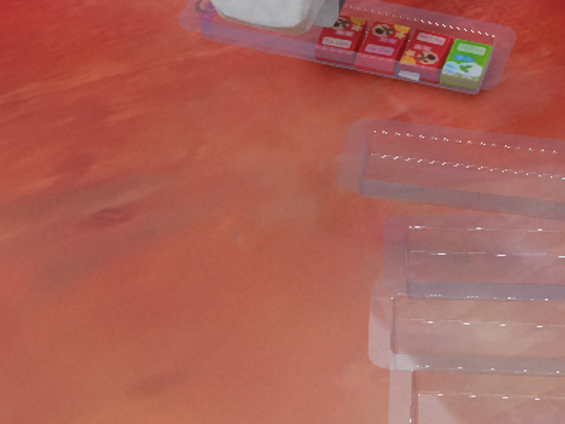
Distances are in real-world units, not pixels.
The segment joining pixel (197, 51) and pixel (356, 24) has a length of 68 mm.
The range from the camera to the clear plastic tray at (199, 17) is 862 mm.
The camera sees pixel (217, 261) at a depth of 769 mm.
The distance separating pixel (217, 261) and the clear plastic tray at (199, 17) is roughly 136 mm.
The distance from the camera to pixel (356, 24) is 863 mm.
